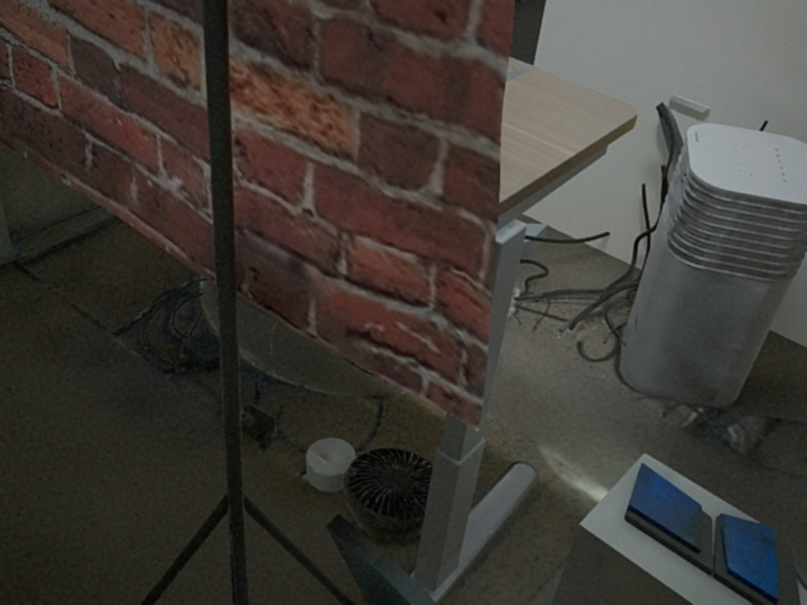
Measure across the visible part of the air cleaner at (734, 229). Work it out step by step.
True span: about 65.2 cm
Edge pixels: (682, 400), (764, 132)
Span in pixels = sqrt((764 - 682)^2 + (400 - 132)^2) = 280 px
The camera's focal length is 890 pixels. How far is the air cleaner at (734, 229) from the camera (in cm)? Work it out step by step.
Distance = focal length * true span / span in pixels = 890 * 65.2 / 280 = 207.2 cm
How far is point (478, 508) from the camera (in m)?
1.814
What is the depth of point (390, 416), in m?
2.038
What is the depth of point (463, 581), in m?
1.713
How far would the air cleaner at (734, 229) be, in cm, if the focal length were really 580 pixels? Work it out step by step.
Distance = focal length * true span / span in pixels = 580 * 65.2 / 280 = 135.1 cm
